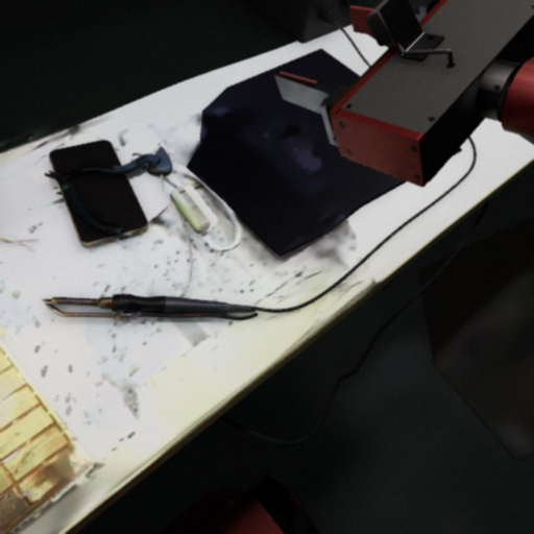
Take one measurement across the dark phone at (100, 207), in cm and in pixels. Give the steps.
Real span: about 8.0 cm
Endpoints: (71, 218), (136, 195)
Span in pixels = sqrt((136 - 71)^2 + (218 - 195)^2) = 69 px
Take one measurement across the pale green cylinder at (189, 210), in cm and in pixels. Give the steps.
Real span: about 6.7 cm
Endpoints: (173, 188), (205, 231)
Span in pixels = sqrt((205 - 173)^2 + (231 - 188)^2) = 54 px
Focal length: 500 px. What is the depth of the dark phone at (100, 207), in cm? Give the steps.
Distance from the camera = focal length * real span / span in pixels = 500 * 8.0 / 69 = 58.0 cm
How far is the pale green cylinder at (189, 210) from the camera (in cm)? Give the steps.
Distance from the camera = focal length * real span / span in pixels = 500 * 6.7 / 54 = 62.0 cm
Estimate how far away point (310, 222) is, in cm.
62.2
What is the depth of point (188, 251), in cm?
57.9
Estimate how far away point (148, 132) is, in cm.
68.6
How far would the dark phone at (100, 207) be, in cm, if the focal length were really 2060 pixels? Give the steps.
Distance from the camera = focal length * real span / span in pixels = 2060 * 8.0 / 69 = 238.8 cm
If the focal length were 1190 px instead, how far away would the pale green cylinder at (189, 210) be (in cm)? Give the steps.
Distance from the camera = focal length * real span / span in pixels = 1190 * 6.7 / 54 = 147.6 cm
